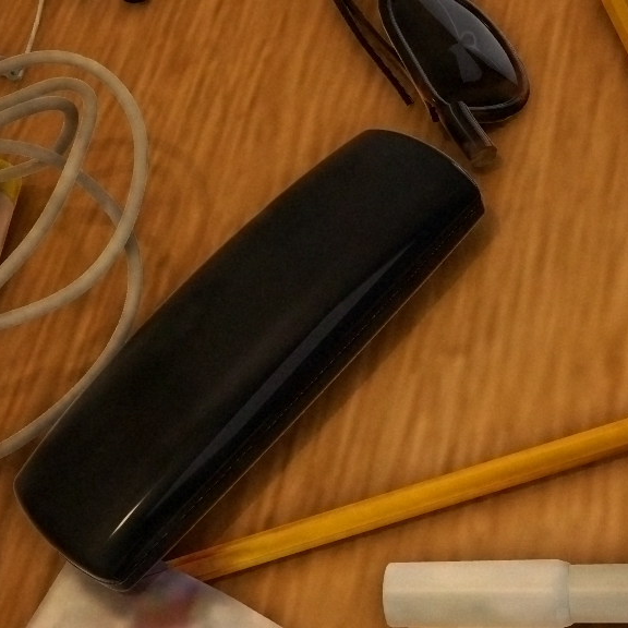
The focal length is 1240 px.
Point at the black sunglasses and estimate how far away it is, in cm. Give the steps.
Location: (443, 57)
Endpoints: (399, 94), (481, 11)
Size in the image = sqrt((481 - 399)^2 + (94 - 11)^2) = 117 px
Real size ≈ 3.9 cm
Depth = focal length * real size / size in the image = 1240 * 3.9 / 117 = 41.3 cm
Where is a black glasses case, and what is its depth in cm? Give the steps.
Location: (117, 487)
Endpoints: (52, 547), (433, 146)
Size in the image = sqrt((433 - 52)^2 + (547 - 146)^2) = 553 px
Real size ≈ 15.5 cm
Depth = focal length * real size / size in the image = 1240 * 15.5 / 553 = 34.8 cm
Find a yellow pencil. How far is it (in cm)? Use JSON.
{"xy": [381, 509], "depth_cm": 32.6}
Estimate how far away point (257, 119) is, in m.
0.425
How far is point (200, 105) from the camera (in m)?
0.437
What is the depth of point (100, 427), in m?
0.341
